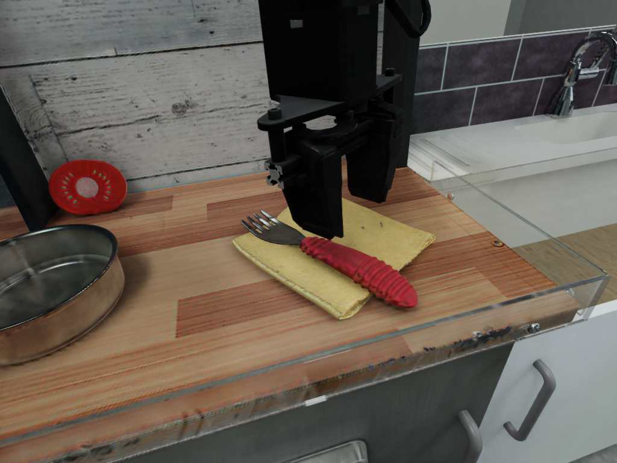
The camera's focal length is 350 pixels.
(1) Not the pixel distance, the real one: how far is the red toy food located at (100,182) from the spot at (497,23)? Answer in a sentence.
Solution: Between the red toy food located at (100,182) and the spot at (497,23), the distance is 105.1 cm.
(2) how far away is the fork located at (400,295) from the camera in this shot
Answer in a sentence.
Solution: Looking through the camera, the fork located at (400,295) is about 19.5 cm away.
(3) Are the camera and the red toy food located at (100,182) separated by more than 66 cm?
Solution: No.
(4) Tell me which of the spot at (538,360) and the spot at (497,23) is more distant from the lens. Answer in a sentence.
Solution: Of the spot at (538,360) and the spot at (497,23), the camera is farther from the spot at (497,23).
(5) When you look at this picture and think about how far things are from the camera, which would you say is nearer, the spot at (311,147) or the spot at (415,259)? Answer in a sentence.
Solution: In the depth comparison of the spot at (311,147) and the spot at (415,259), the closer one is the spot at (311,147).
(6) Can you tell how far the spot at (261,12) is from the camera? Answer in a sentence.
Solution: Judging by eye, the spot at (261,12) is 15.7 cm from the camera.
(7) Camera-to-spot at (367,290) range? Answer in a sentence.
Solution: From the lens, the spot at (367,290) is about 20.5 cm away.
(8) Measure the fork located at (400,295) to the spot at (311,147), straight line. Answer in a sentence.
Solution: The distance of the fork located at (400,295) from the spot at (311,147) is about 9.9 cm.
